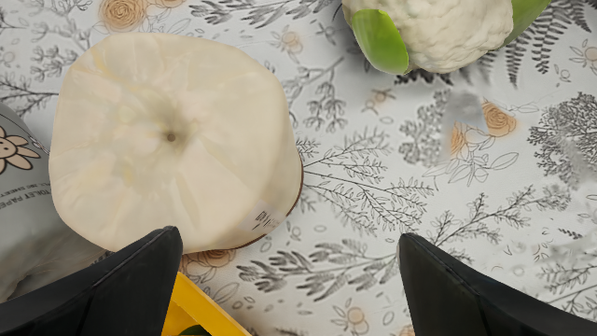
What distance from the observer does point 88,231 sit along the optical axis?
0.662 ft

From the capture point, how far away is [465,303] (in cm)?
9.7

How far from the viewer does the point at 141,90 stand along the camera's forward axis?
0.209 m

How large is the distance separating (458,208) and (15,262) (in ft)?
0.876

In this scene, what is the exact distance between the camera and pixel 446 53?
25.8 centimetres

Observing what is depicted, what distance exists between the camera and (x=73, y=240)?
0.258 m

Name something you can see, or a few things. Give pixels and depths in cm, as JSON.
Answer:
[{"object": "beige paper roll", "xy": [237, 150], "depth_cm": 20.3}]

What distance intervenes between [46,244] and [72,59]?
0.557ft

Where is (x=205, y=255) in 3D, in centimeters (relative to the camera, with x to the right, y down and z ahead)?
(-6.5, 6.1, 31.1)

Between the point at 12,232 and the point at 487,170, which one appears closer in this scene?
the point at 12,232

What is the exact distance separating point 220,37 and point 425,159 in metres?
0.178

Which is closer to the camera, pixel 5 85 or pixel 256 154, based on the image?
pixel 256 154

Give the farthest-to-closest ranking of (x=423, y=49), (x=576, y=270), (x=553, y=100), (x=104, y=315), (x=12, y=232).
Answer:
1. (x=553, y=100)
2. (x=576, y=270)
3. (x=423, y=49)
4. (x=12, y=232)
5. (x=104, y=315)

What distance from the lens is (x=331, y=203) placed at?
310 mm

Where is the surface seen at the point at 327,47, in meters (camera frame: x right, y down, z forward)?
(0.022, -0.090, 0.332)

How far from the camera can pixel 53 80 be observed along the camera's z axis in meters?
0.345

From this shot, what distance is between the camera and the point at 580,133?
0.304m

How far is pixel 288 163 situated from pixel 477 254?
14.9 cm
